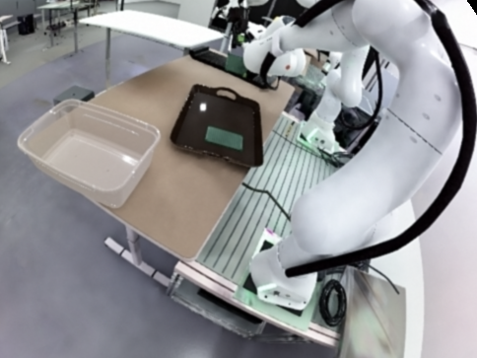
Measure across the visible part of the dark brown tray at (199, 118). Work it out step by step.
Real span: about 28.7 cm
Edge pixels: (180, 111), (261, 133)
Span in pixels = sqrt((261 - 180)^2 + (133 - 111)^2) = 84 px
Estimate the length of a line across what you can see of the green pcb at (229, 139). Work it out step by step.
Real span: about 11.9 cm
Edge pixels: (207, 133), (242, 143)
Span in pixels = sqrt((242 - 207)^2 + (143 - 133)^2) = 36 px
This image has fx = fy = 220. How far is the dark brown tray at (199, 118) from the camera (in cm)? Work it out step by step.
Depth = focal length * real span / span in pixels = 220 * 28.7 / 84 = 75.2 cm
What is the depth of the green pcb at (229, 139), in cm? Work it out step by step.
Depth = focal length * real span / span in pixels = 220 * 11.9 / 36 = 72.7 cm
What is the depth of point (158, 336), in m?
1.051
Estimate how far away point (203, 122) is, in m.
0.719
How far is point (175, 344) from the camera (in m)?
1.046
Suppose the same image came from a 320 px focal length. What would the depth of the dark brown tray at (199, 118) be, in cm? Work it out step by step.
Depth = focal length * real span / span in pixels = 320 * 28.7 / 84 = 109.3 cm
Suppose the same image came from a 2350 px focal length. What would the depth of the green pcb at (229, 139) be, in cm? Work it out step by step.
Depth = focal length * real span / span in pixels = 2350 * 11.9 / 36 = 776.8 cm
